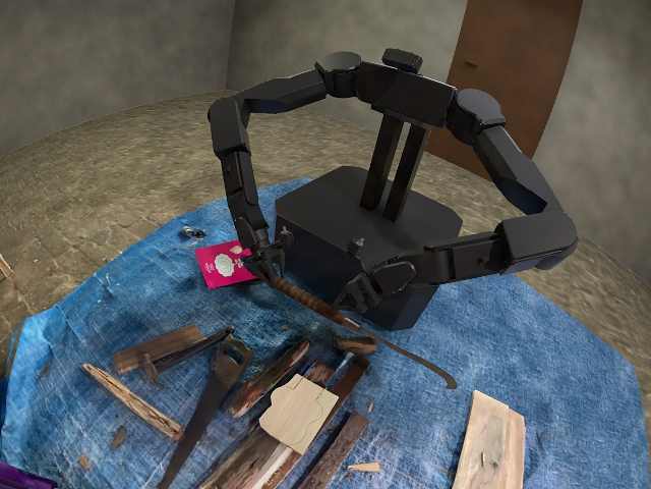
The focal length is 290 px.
Measure the handsaw located at (204, 411) to the long dark plank located at (354, 427), straight line.
A: 27 cm B: 55 cm C: 38 cm D: 80 cm
Answer:
C
What distance is there between the weathered wooden stick located at (149, 411) and the small wood block located at (361, 347)?
A: 61 cm B: 39 cm
Answer:
A
need distance the short brown board located at (177, 337) to the sickle located at (298, 297)
A: 170 cm B: 82 cm C: 40 cm
Answer:
C
What depth would a depth sensor at the camera report for the short brown board located at (177, 337)?
A: 314 cm B: 74 cm C: 152 cm
Answer:
B
